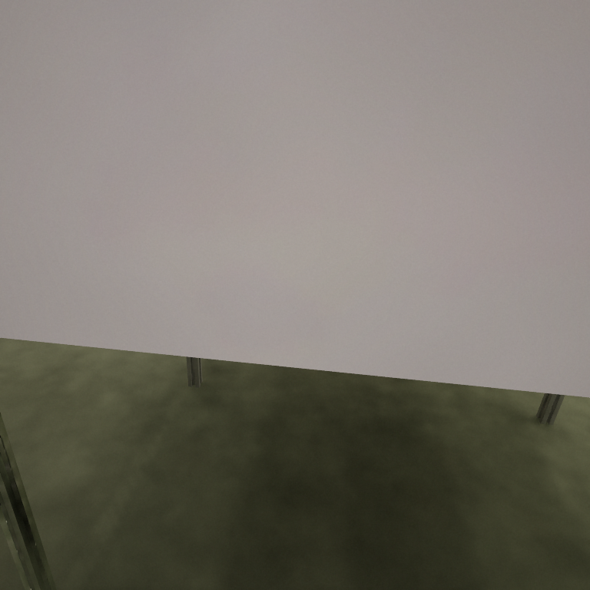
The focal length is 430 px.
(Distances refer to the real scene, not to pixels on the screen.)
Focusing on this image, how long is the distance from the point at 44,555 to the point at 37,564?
0.056 feet

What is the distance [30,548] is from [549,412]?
1.427 m

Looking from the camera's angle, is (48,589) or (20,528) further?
(48,589)

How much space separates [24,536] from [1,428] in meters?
0.201

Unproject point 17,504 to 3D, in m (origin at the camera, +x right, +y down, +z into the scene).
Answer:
(-0.411, 0.310, 0.634)

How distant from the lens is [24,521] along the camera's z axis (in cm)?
66.6

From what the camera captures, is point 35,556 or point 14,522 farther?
point 35,556

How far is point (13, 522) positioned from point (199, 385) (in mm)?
848

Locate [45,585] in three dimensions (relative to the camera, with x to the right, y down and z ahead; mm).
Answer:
(-429, 501, 738)

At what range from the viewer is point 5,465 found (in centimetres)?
61.4

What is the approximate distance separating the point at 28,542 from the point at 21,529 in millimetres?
38

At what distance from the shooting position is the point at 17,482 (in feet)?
2.065

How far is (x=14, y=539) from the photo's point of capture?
0.667 m

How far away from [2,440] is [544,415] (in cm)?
146.4

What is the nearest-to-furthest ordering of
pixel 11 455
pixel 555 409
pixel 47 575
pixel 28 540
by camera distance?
pixel 11 455 < pixel 28 540 < pixel 47 575 < pixel 555 409

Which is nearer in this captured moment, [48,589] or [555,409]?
[48,589]

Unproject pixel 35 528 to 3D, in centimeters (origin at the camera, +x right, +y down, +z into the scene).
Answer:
(-41.3, 37.1, 68.3)

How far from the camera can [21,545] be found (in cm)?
66.2

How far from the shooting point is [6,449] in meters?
0.601

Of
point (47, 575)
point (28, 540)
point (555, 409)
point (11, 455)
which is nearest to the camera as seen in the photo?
point (11, 455)

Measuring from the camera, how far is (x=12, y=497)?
0.623 meters

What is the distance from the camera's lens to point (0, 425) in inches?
23.04

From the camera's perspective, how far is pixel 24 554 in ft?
2.200
